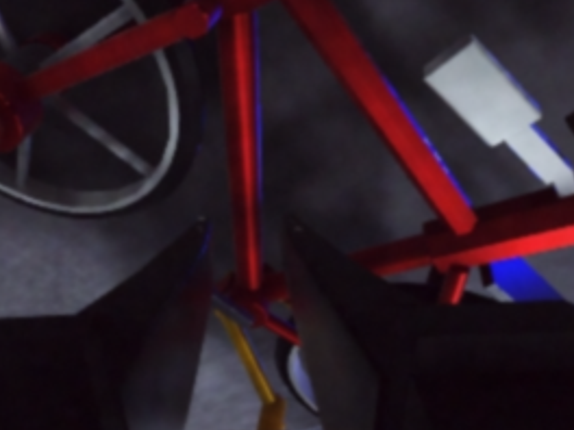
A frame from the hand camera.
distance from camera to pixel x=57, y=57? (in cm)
Somewhere near 10.9 cm.
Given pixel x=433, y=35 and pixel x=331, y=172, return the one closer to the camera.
Pixel x=433, y=35 is nearer.
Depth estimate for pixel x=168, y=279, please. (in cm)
It's 9.2 cm away.
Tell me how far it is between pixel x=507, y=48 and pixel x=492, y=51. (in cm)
Somewhere around 0.4 cm.
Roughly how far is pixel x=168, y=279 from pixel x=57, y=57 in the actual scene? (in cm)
Somewhere around 6.5 cm.
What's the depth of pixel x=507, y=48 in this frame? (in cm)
Close to 14.1 cm.
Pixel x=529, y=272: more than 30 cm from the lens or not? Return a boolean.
False
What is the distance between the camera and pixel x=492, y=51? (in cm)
Estimated at 14.1 cm.
